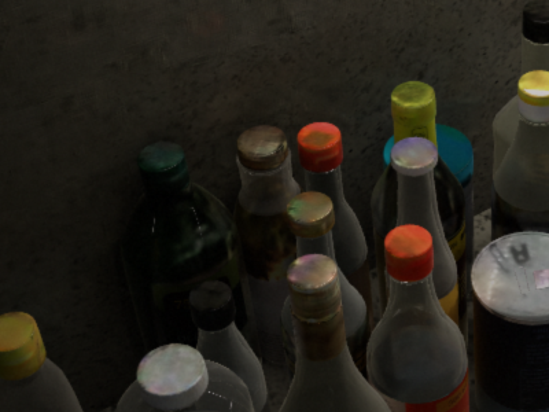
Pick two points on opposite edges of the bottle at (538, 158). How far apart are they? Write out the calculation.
Real span ≈ 12.2 cm
Endpoints: (535, 231), (543, 71)
Span in the image = √((543 - 535)² + (231 - 71)²) = 160 px
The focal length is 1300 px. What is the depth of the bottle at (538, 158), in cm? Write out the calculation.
Distance from the camera = focal length × real span / span in the image = 1300 × 12.2 / 160 = 99.1 cm
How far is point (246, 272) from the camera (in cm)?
97.4
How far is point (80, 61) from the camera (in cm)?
82.9
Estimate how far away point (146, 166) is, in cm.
88.0
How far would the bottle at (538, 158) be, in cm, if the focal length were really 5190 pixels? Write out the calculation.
Distance from the camera = focal length × real span / span in the image = 5190 × 12.2 / 160 = 395.7 cm
